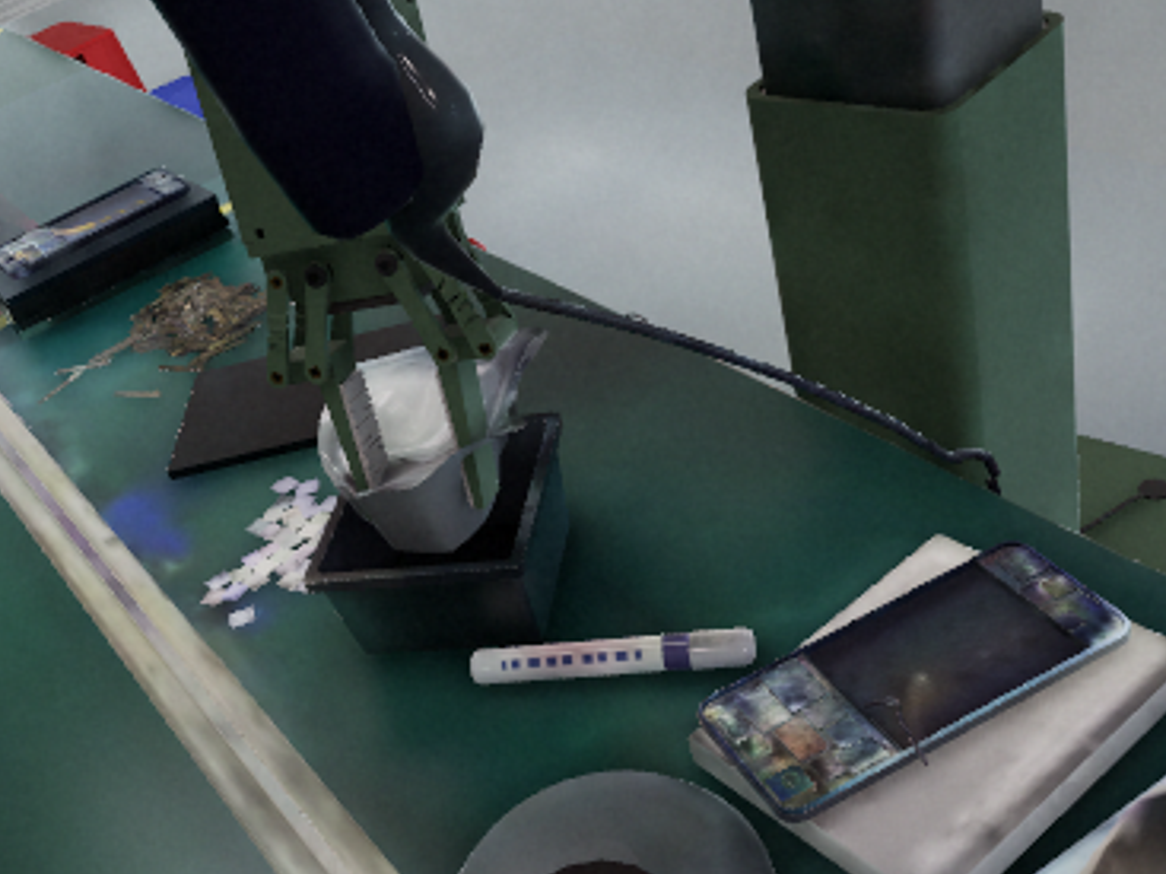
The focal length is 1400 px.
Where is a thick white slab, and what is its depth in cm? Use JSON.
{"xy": [945, 818], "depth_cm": 52.7}
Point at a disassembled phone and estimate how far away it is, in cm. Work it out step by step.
Pixel: (1027, 618)
Opposite edges: (739, 772), (1088, 588)
Apparent span = √((1088 - 739)² + (772 - 588)²) = 395 px
Real span ≈ 17.1 cm
Distance = focal length × real span / apparent span = 1400 × 17.1 / 395 = 60.6 cm
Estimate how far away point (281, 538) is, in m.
0.814
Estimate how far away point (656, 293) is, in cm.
245.1
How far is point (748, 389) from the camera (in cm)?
81.5
